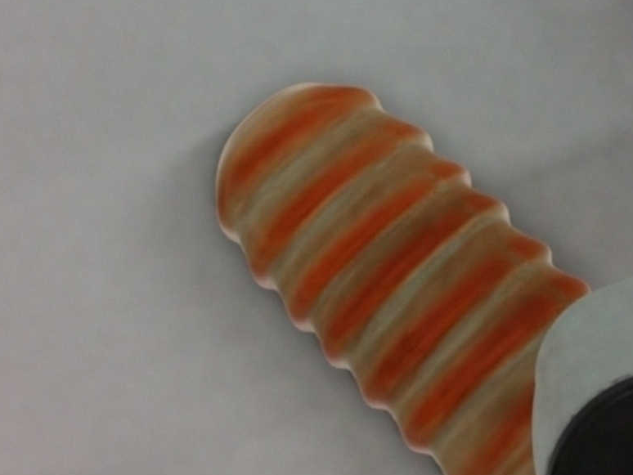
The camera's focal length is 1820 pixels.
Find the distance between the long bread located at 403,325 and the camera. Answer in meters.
0.477 meters
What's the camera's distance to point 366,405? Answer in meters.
0.516 meters
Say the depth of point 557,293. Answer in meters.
0.476 meters
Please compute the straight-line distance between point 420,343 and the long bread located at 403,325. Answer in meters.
0.007 meters
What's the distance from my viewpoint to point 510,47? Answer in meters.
0.538 meters
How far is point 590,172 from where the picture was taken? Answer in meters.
0.525 meters
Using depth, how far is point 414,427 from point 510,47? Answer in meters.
0.126 meters
